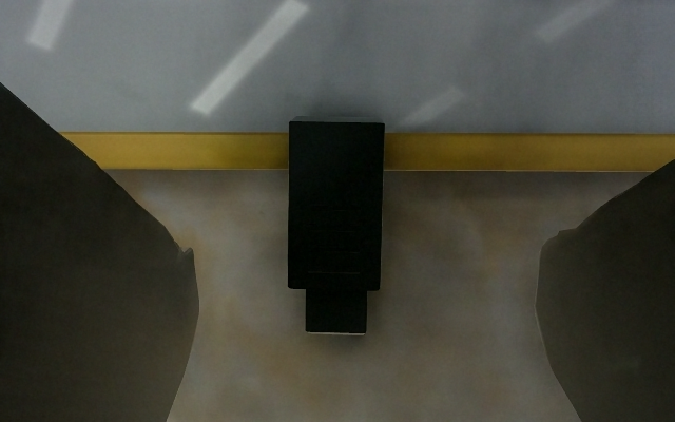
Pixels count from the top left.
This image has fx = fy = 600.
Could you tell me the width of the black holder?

The black holder: about 1.3 centimetres.

